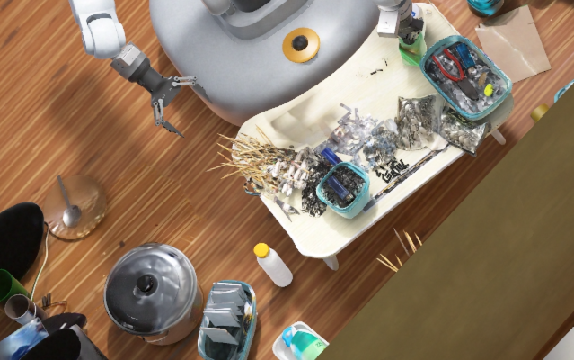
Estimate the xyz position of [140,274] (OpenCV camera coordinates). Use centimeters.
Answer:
(-36.3, 23.5, 441.4)

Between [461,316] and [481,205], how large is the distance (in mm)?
384

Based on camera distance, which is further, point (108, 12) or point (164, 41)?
point (164, 41)

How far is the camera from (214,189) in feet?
15.21

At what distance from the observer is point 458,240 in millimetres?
3428

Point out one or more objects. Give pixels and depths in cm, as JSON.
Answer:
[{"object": "round translucent dish", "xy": [55, 205], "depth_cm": 473.3}, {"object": "large pot", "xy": [188, 319], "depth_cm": 442.9}, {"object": "metal pot lid", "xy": [144, 289], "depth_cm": 437.4}]

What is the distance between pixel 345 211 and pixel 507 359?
0.51 m

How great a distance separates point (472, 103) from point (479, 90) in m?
0.04

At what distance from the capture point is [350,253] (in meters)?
4.47

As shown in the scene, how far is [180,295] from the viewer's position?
437.7cm

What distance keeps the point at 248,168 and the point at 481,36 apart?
29.98 inches

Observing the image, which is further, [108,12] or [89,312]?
[89,312]

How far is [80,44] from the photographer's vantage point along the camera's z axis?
491.1cm

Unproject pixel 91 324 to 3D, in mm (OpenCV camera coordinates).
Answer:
(-504, 371, 4581)

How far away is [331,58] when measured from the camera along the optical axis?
4416mm

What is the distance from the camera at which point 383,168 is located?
13.850 ft

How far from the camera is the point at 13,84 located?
4.92 metres
